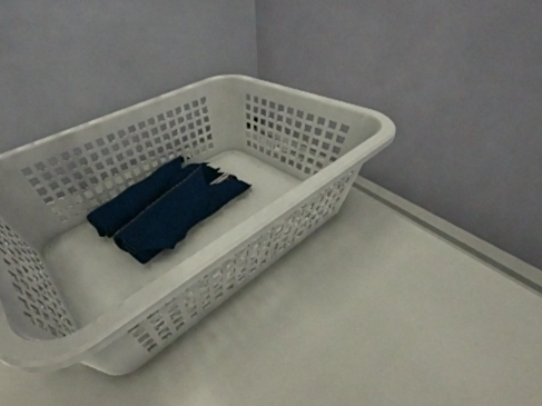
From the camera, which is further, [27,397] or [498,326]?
[498,326]

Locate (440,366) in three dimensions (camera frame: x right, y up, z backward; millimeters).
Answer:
(118, -118, -246)

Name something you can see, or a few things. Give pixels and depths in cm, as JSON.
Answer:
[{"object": "white plastic basket", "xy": [220, 250], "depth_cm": 19.0}, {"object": "dark blue rolled napkin", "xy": [177, 203], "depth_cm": 34.3}]

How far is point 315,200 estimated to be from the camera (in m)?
0.292

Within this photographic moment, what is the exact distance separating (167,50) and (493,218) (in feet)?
1.445

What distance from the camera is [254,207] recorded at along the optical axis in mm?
379

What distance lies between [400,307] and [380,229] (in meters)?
0.094

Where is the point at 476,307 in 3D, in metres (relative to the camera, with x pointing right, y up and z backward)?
(0.163, -0.086, -0.286)

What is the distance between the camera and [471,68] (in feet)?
1.024

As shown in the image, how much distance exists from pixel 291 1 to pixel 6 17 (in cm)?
34.0

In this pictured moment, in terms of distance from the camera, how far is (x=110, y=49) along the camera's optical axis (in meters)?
0.390

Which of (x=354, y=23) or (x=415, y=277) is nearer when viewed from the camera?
(x=415, y=277)

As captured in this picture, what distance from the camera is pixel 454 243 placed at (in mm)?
359

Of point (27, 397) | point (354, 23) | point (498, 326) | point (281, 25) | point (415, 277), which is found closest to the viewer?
point (27, 397)

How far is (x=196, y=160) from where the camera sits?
0.449 metres

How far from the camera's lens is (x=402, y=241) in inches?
13.48

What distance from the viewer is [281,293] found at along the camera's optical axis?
0.953ft

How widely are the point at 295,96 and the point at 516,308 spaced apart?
28.7cm
